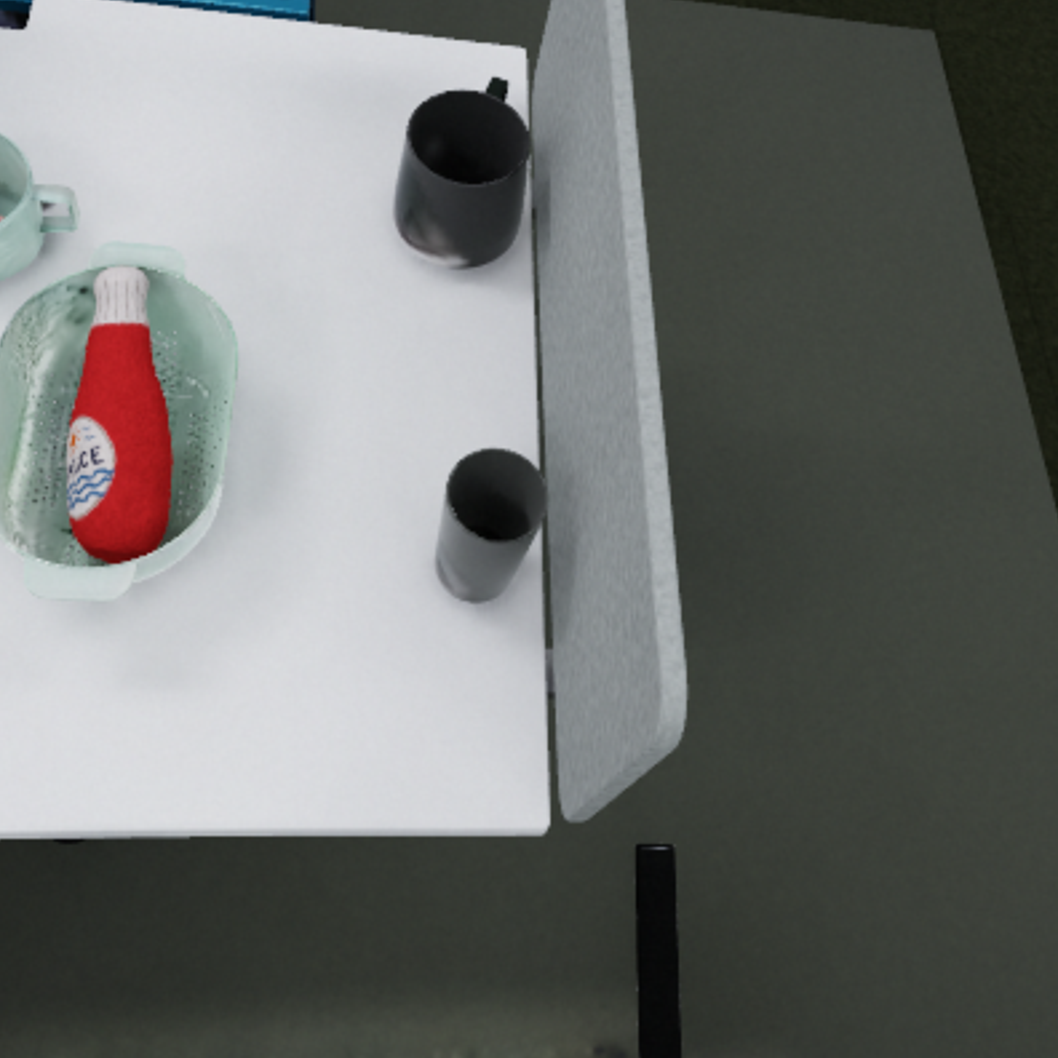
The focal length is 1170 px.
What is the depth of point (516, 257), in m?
1.152
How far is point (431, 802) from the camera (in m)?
0.899
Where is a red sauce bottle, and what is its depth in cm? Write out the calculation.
Location: (134, 516)
Edges: (120, 265), (120, 558)
Apparent size = 558 − 265 = 293 px
Real size ≈ 23.1 cm
Distance = focal length × real size / apparent size = 1170 × 23.1 / 293 = 92.2 cm
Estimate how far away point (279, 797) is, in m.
0.879
